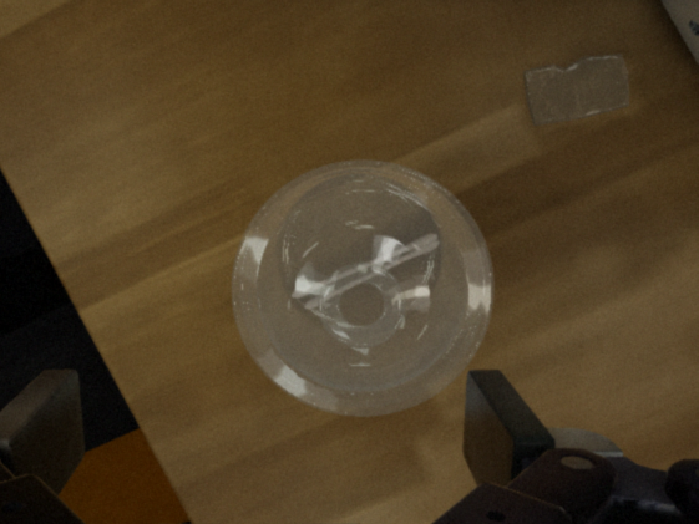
### How far are the fingers' ends from the clear lid near (399, 313)? Roughly is fine. Tell me briefly.
Around 7 centimeters to the clear lid near (399, 313).

### How far should the fingers shift up or down, in the wrist frame, to be in line with pixel (679, 201)? Roughly is fine. Tell me briefly.
Estimate: 3 centimeters up.

### Should the TCP slide left or right to align with pixel (679, 201)? Tell me briefly.
Right!

### Left or right of the gripper: pixel (502, 311)? Tell me briefly.
For pixel (502, 311), it's right.

### Is it a move to the right to line the TCP up with pixel (603, 254)? Reply YES or NO.
YES

### In the direction the gripper is pointing, how far off is pixel (679, 201)? Roughly is fine. Tell me briefly.
17 centimeters along the approach axis.

